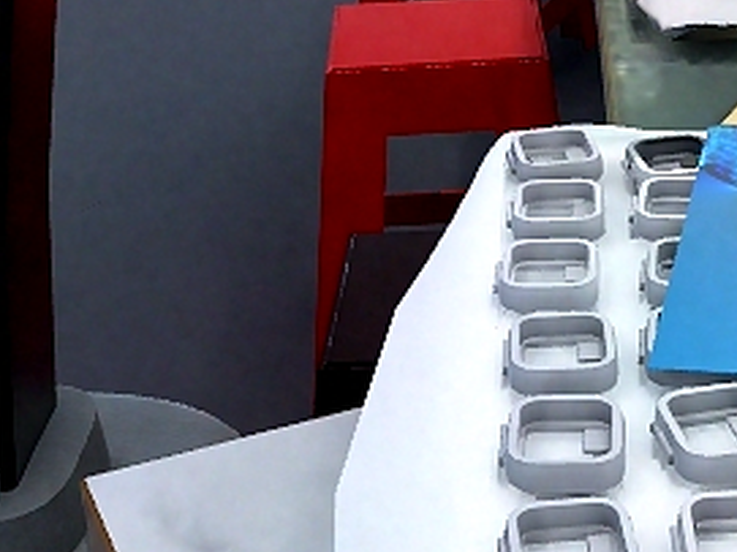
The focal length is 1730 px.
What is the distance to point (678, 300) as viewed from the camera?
698mm

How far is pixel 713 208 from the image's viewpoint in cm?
77.6

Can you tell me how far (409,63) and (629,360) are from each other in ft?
4.77

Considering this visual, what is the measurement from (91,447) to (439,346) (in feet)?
3.01

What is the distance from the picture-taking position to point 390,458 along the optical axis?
68.6 cm

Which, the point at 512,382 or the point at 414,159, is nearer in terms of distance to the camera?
the point at 512,382

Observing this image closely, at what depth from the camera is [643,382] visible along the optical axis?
669 mm

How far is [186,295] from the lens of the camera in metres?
2.62

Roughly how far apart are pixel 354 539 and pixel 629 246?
0.679 feet

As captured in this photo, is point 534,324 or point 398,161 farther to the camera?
point 398,161

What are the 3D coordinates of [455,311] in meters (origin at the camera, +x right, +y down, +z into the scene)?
(0.038, 0.015, 0.755)

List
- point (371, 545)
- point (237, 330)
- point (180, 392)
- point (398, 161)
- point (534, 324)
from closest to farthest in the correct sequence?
1. point (371, 545)
2. point (534, 324)
3. point (180, 392)
4. point (237, 330)
5. point (398, 161)

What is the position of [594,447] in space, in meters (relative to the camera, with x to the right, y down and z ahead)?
(0.082, 0.062, 0.623)

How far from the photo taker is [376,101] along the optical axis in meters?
2.12

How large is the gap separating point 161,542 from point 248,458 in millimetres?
87

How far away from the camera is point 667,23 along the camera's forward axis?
120.8 cm

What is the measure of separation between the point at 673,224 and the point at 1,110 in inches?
28.55

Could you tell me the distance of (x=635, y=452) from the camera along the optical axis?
2.045ft

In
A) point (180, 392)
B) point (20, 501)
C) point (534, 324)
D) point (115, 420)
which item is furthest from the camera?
point (180, 392)

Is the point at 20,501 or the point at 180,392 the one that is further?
the point at 180,392

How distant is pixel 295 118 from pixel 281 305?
0.78 meters

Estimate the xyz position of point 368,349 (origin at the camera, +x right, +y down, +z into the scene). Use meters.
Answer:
(0.000, 0.062, 1.461)

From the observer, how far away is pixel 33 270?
4.971 feet
